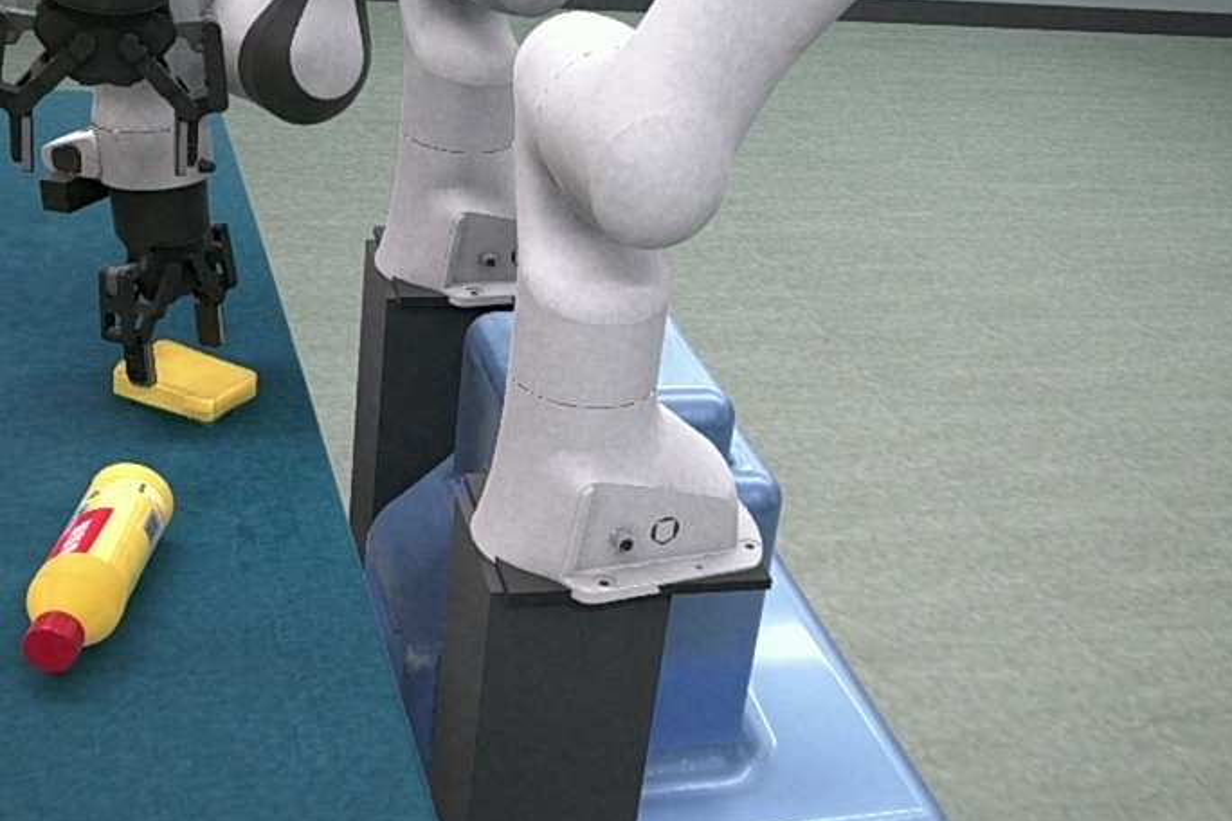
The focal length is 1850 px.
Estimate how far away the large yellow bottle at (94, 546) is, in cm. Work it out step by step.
Actual size ≈ 5.8 cm
Endpoints: (63, 531), (142, 570)
Apparent size = √((142 − 63)² + (570 − 531)²) = 88 px
Distance = focal length × actual size ÷ apparent size = 1850 × 5.8 ÷ 88 = 121.9 cm
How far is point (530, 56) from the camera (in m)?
1.30
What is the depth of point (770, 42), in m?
1.22
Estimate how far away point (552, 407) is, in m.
1.32
